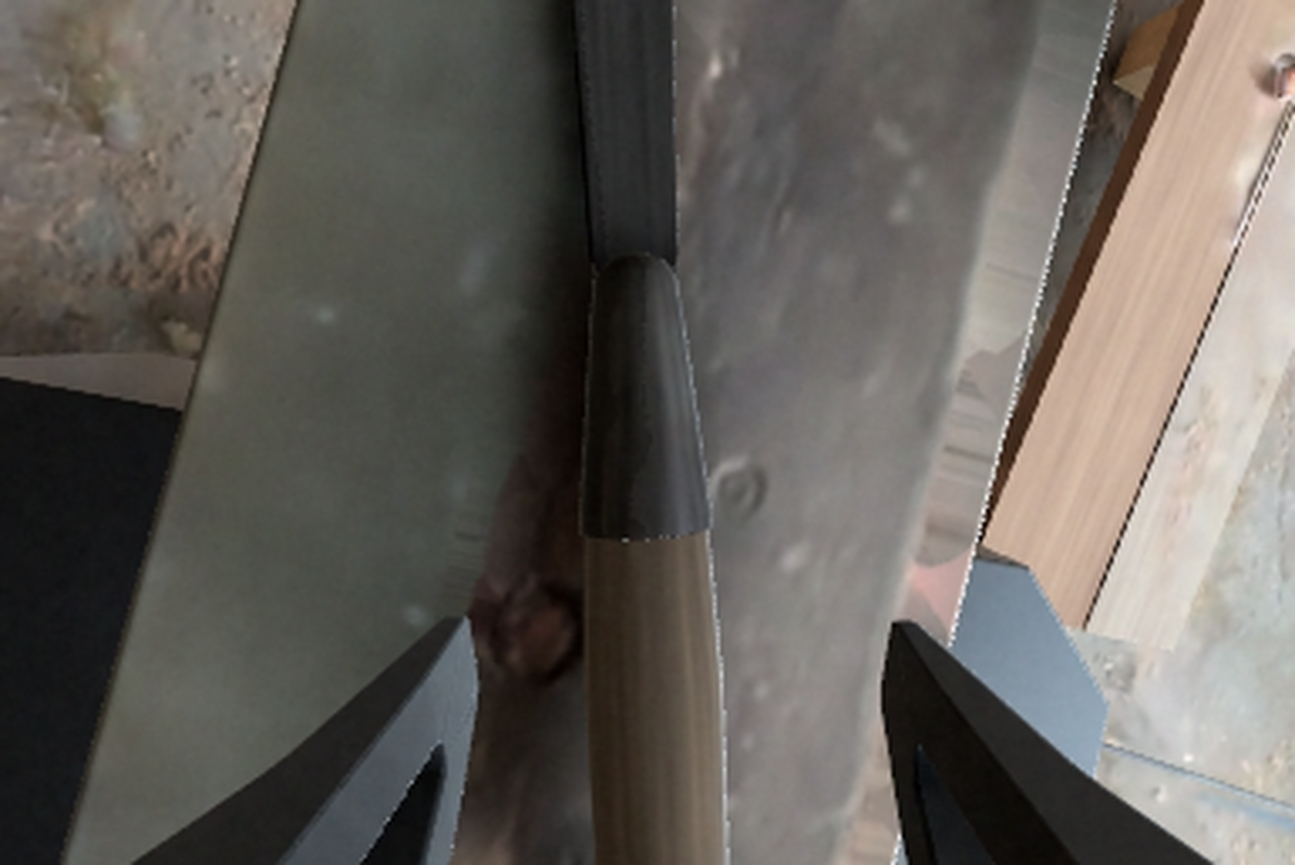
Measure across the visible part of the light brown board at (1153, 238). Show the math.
Physical size ≈ 10.3 cm
Endpoints: (1094, 215), (1227, 269)
Apparent size = √((1227 − 1094)² + (269 − 215)²) = 144 px
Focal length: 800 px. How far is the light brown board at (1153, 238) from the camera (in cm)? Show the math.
Distance from the camera = focal length × physical size / apparent size = 800 × 10.3 / 144 = 57.2 cm
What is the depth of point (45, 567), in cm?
31.0
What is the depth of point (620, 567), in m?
0.147
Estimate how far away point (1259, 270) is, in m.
0.573
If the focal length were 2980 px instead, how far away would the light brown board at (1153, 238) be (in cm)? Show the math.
Distance from the camera = focal length × physical size / apparent size = 2980 × 10.3 / 144 = 213.2 cm
